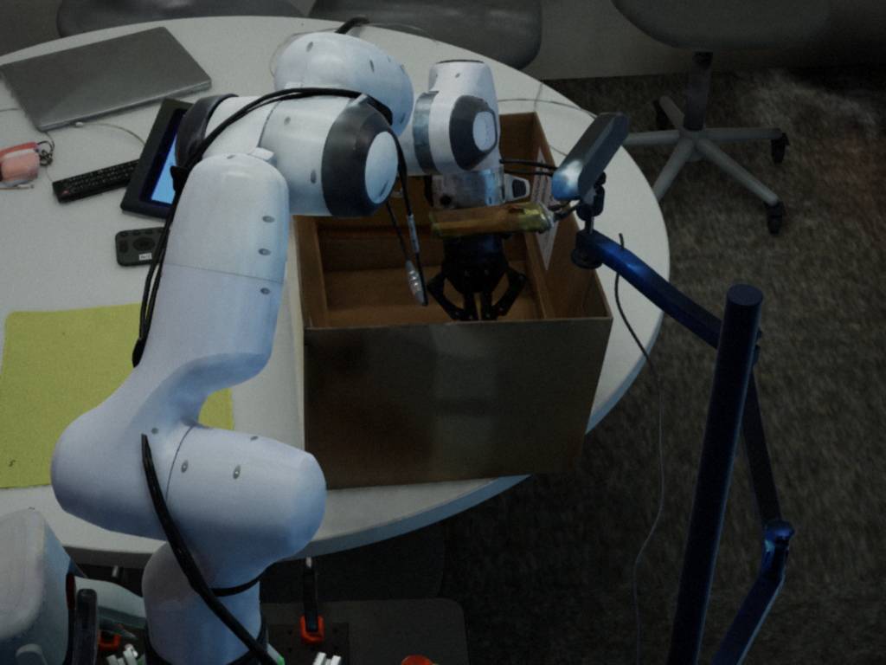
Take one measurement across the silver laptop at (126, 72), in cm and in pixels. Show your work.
True span ≈ 31.6 cm
Edges: (17, 99), (192, 57)
Apparent span = √((192 - 17)² + (99 - 57)²) = 180 px
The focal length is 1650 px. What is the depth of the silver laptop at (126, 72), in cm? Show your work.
Distance = focal length × true span / apparent span = 1650 × 31.6 / 180 = 289.7 cm
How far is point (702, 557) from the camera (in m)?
1.17
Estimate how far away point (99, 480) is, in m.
1.46
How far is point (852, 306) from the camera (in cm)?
360.2
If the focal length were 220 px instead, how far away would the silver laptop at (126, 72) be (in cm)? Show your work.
Distance = focal length × true span / apparent span = 220 × 31.6 / 180 = 38.6 cm
